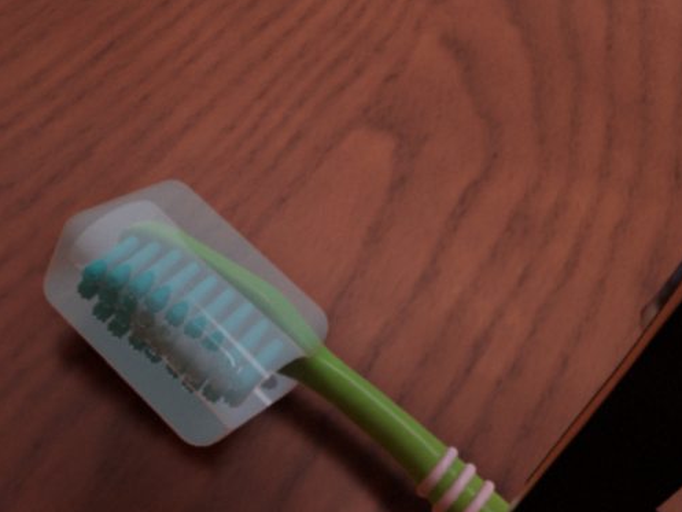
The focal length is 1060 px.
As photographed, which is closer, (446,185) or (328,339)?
(328,339)

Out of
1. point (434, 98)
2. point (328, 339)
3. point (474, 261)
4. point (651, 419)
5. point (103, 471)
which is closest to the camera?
point (651, 419)

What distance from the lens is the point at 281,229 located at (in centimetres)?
18.3

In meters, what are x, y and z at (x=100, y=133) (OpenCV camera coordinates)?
(-0.042, -0.021, 0.184)

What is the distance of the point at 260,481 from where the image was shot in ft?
0.499

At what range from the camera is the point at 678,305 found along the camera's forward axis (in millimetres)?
73

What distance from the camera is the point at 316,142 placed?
0.653 feet

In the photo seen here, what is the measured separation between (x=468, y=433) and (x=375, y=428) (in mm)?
22

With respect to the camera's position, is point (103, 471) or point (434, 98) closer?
point (103, 471)

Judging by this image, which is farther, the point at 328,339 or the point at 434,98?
the point at 434,98

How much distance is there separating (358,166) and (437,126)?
2.3cm

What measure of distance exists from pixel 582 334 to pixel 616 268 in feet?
0.066

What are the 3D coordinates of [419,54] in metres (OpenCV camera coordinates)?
(0.017, -0.043, 0.226)

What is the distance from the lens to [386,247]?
0.616ft

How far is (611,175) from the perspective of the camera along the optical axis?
220 mm

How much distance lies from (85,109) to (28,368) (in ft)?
0.180

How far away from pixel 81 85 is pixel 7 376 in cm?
6.2

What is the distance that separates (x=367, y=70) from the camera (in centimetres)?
21.7

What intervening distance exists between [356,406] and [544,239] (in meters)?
0.065

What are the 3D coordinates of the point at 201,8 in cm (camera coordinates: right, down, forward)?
(-2.8, -5.0, 21.3)

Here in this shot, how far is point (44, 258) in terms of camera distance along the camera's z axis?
16.4 centimetres

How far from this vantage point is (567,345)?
186 mm

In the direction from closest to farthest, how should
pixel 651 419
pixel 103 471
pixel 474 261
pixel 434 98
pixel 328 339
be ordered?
pixel 651 419 < pixel 103 471 < pixel 328 339 < pixel 474 261 < pixel 434 98
